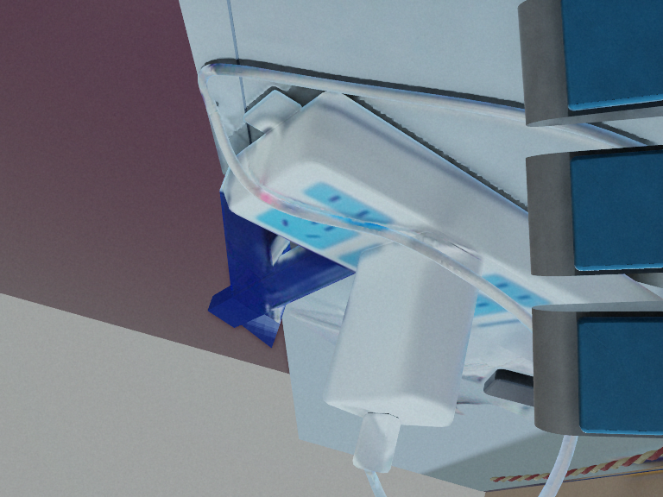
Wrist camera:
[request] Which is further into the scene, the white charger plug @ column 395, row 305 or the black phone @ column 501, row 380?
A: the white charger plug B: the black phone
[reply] B
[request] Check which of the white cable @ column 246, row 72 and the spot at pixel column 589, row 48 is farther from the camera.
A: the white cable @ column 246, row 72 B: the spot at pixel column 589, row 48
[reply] A
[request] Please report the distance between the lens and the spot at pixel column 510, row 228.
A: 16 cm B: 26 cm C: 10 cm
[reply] B
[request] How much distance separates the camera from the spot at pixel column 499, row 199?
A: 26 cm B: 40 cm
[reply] A
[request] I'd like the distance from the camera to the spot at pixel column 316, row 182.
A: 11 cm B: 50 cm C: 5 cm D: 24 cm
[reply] D
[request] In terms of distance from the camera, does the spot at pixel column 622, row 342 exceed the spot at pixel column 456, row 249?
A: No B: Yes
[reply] A
